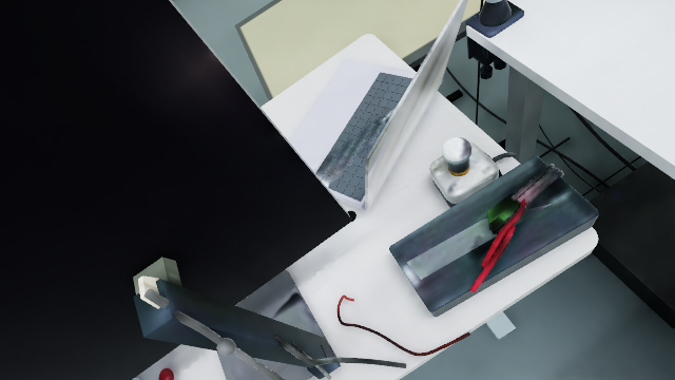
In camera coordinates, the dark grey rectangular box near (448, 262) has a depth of 477 mm.
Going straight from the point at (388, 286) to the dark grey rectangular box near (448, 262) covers 102 mm.
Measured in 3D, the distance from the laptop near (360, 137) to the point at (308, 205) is 314 mm.
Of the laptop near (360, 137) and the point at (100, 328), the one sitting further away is the laptop near (360, 137).
